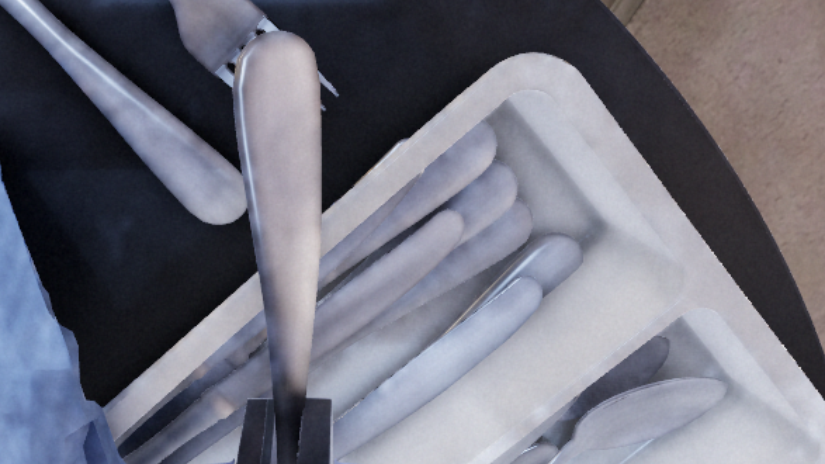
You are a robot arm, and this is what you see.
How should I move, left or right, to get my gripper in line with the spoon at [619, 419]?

right

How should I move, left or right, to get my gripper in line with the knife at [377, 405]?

right

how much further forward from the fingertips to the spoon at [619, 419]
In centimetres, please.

10.4 cm

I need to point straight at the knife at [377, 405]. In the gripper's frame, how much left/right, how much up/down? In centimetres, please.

right: 2.8 cm; down: 3.0 cm

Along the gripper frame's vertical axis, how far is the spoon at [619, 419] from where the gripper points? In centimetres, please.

down: 4.7 cm

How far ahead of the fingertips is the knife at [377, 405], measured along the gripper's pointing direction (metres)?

0.081 m

